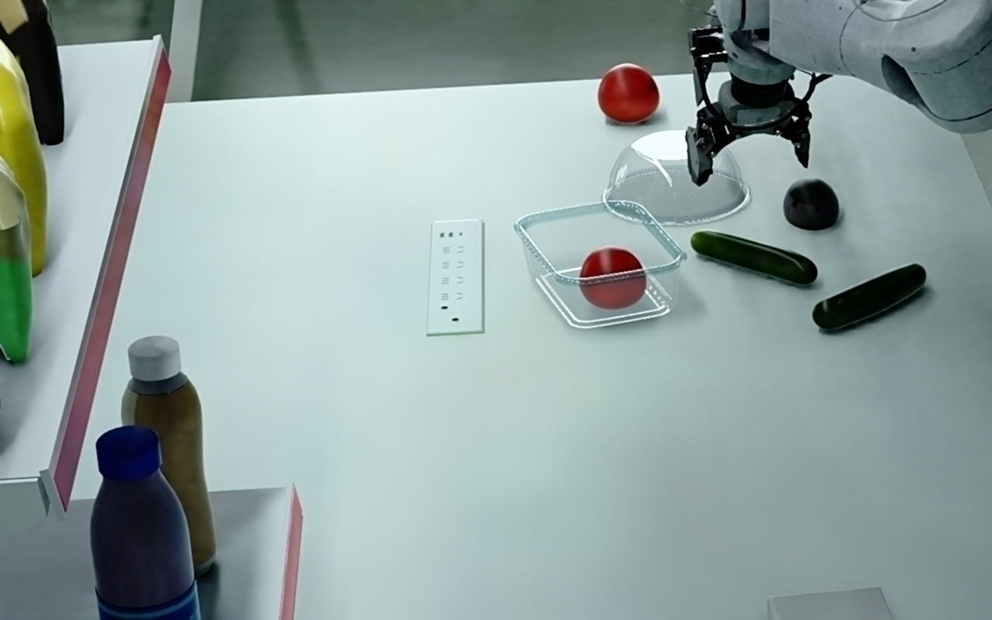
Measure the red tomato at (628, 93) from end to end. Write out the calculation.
Physical span ~ 7.5 cm
Edge pixels: (597, 93), (659, 93)
Apparent span = 659 - 597 = 62 px
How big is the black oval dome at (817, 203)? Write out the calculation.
Physical span ~ 6.3 cm
Edge pixels: (782, 203), (839, 203)
Apparent span = 839 - 782 = 57 px
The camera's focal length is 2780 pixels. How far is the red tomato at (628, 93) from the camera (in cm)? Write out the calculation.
Depth = focal length * physical span / apparent span = 2780 * 7.5 / 62 = 336.3 cm
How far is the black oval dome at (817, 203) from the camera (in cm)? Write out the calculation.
Depth = focal length * physical span / apparent span = 2780 * 6.3 / 57 = 307.3 cm
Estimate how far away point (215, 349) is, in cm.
286.0
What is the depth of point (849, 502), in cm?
248.5
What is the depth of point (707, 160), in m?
2.883
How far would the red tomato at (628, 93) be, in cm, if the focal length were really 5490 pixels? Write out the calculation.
Depth = focal length * physical span / apparent span = 5490 * 7.5 / 62 = 664.1 cm
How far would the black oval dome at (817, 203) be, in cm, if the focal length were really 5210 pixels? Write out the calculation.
Depth = focal length * physical span / apparent span = 5210 * 6.3 / 57 = 575.8 cm
